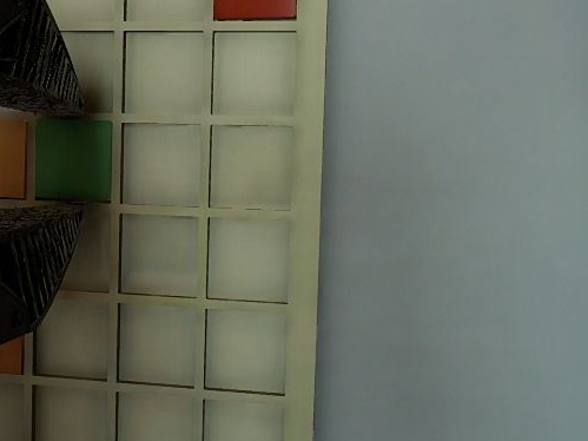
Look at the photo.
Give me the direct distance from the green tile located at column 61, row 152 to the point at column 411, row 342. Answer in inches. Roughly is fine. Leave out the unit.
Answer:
5
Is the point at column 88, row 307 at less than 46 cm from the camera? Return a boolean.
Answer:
True
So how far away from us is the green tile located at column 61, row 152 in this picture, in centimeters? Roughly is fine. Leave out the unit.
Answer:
20
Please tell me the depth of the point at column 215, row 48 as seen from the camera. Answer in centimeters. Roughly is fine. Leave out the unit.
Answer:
19
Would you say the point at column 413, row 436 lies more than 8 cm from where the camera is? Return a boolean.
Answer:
True
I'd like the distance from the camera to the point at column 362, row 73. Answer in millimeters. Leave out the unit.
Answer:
190
